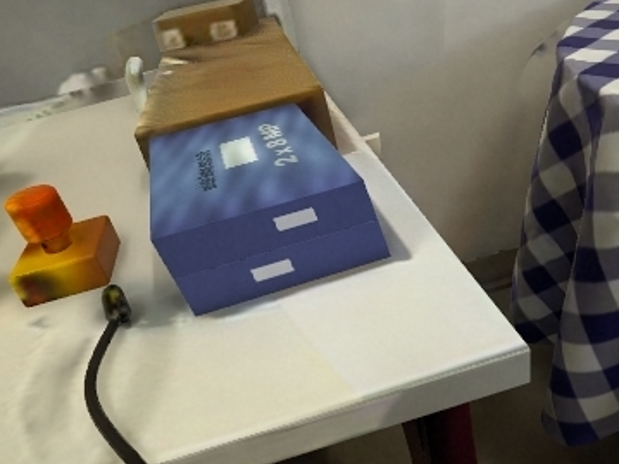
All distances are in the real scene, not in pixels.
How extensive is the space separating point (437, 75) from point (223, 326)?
0.844 metres

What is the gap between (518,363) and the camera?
0.290 meters

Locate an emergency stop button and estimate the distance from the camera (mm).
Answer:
(90,264), 405 mm

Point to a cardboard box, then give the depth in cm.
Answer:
[216,83], 58.1 cm

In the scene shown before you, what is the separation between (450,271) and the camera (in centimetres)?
34.9

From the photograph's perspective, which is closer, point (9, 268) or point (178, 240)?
point (178, 240)

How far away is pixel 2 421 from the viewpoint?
0.323 meters

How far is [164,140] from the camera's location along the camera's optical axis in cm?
48.4

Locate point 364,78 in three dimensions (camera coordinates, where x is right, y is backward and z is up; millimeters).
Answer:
(112, -999, 315)

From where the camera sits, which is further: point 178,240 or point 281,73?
point 281,73

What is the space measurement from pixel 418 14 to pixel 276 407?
87.3 cm

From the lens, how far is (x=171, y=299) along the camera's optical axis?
38.7 centimetres

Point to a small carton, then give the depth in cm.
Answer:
(204, 19), 76.6 cm

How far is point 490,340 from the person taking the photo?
0.970 ft

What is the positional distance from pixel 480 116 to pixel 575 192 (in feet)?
1.522

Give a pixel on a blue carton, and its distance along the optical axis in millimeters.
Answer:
(268,195), 352 millimeters

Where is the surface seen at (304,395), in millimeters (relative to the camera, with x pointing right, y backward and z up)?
(-3, -292, -90)

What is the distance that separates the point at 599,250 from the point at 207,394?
0.461 m

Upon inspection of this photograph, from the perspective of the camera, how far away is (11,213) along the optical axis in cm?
38.4

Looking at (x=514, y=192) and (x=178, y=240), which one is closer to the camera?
(x=178, y=240)

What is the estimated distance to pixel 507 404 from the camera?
1.092 metres
